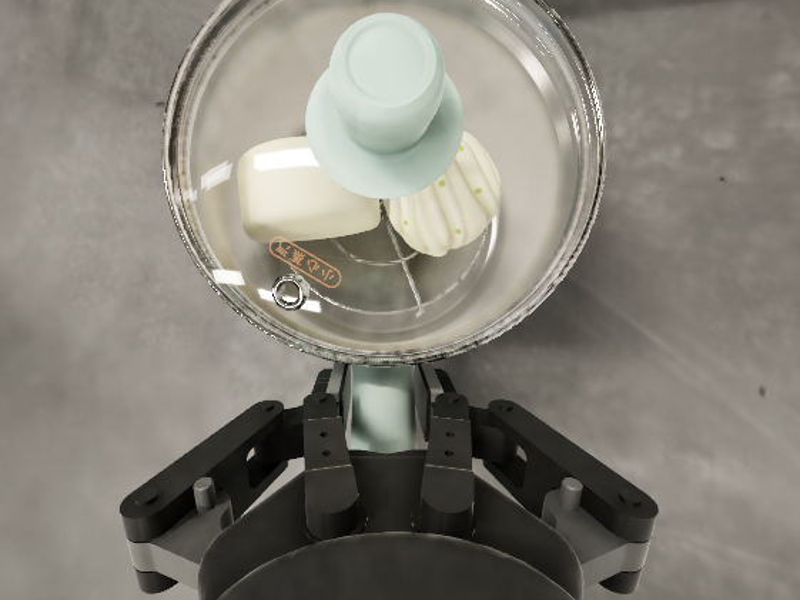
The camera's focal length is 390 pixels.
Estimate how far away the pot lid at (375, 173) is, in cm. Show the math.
True size ≈ 15.4 cm
Endpoints: (162, 173), (604, 173)
Size in pixels = 604 - 162 = 442 px
Depth = focal length × true size / size in pixels = 390 × 15.4 / 442 = 13.6 cm
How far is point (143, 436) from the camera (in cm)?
23.1
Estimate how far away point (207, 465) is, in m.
0.111
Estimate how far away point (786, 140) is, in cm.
23.4
